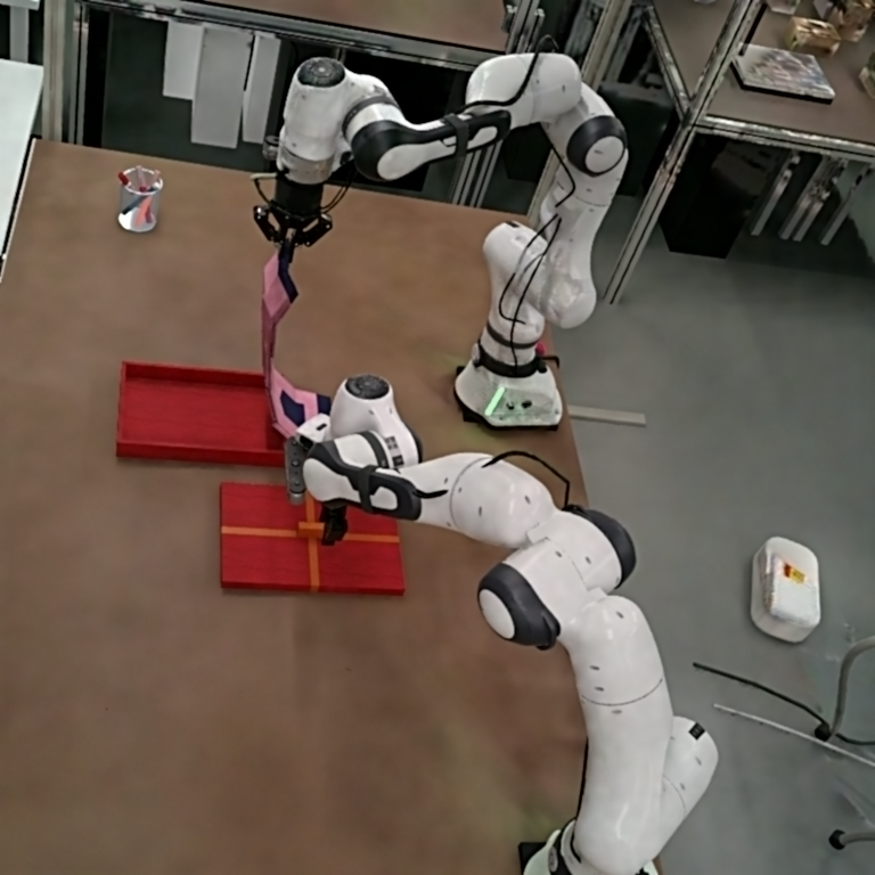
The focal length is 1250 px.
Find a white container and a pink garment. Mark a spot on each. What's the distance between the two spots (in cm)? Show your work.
White container: pixel (793, 583), depth: about 335.2 cm
Pink garment: pixel (303, 407), depth: about 243.8 cm
Gap across the image: about 130.2 cm
Depth gap = 335.2 - 243.8 = 91.4 cm
Straight-line distance = sqrt(gap across the image^2 + depth gap^2) = sqrt(130.2^2 + 91.4^2) = 159.1 cm
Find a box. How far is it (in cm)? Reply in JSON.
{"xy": [176, 422], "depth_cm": 235.4}
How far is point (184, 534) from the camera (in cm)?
219.0
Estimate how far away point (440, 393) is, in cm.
259.0
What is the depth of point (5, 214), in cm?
263.1
